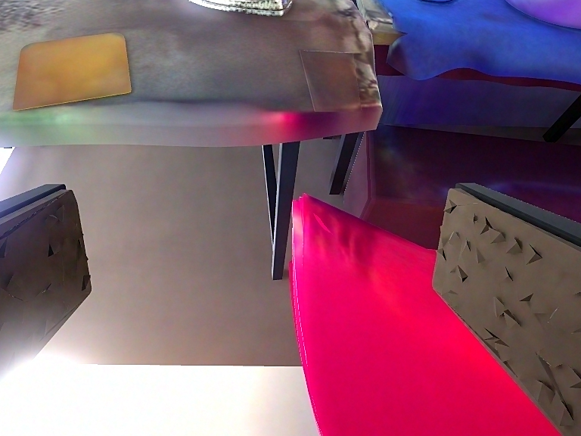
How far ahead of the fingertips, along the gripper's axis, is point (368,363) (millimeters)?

Around 217 mm to go.

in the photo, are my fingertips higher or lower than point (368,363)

In the photo, the fingertips appear higher than point (368,363).

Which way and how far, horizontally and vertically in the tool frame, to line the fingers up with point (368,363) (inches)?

Move the gripper 4.2 in right and 9.1 in down.

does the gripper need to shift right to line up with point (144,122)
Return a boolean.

False

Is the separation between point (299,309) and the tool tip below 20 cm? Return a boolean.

False

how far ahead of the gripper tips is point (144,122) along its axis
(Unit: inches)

Approximately 16.4 in.

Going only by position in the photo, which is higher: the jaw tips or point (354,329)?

In the photo, the jaw tips appear higher than point (354,329).

